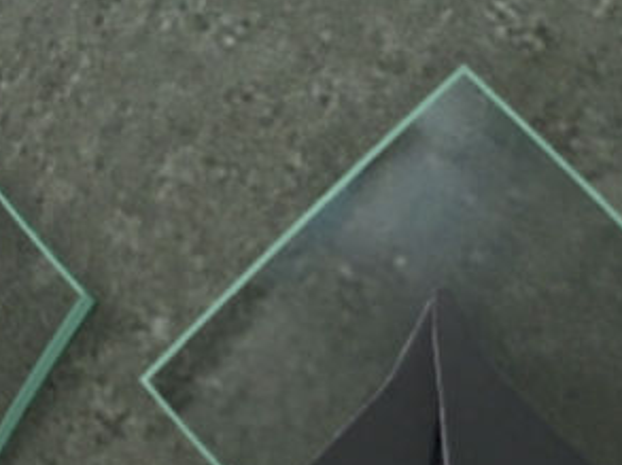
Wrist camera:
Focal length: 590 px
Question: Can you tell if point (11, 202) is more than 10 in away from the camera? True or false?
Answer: false

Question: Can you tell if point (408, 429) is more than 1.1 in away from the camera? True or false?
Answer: true

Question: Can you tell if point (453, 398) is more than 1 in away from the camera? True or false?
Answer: true

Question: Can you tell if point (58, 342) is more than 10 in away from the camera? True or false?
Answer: false

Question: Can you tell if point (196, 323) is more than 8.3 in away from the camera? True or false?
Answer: false

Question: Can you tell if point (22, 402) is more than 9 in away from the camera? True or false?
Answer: false

